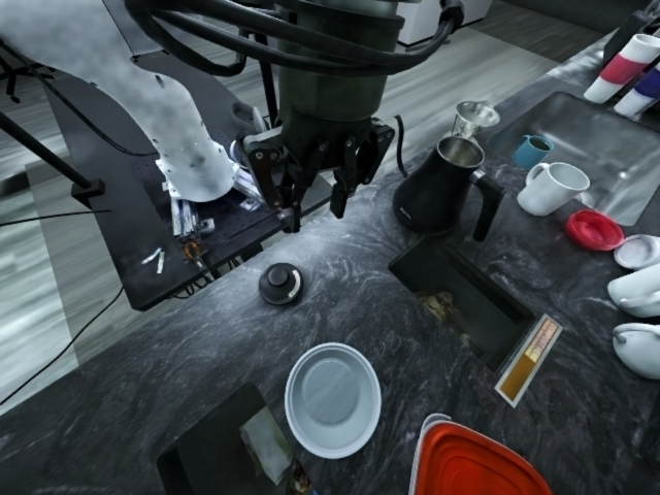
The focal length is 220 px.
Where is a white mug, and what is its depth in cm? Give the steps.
Location: (568, 178)
Edges: (536, 165), (562, 205)
Size in the image = √((562 - 536)² + (205 - 165)²) = 48 px
True size ≈ 11.0 cm
Distance from the camera = focal length · true size / size in the image = 220 · 11.0 / 48 = 50.4 cm
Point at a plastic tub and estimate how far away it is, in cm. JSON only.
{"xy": [343, 407], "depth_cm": 32.6}
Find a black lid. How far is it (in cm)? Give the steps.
Location: (272, 279)
Edges: (259, 284), (304, 284)
Size in the image = 304 - 259 = 45 px
True size ≈ 8.0 cm
Distance from the camera = focal length · true size / size in the image = 220 · 8.0 / 45 = 39.1 cm
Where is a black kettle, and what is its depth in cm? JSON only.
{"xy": [433, 180], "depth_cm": 39.9}
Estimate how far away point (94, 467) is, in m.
0.29
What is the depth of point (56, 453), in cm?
29.2
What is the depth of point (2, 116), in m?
0.47
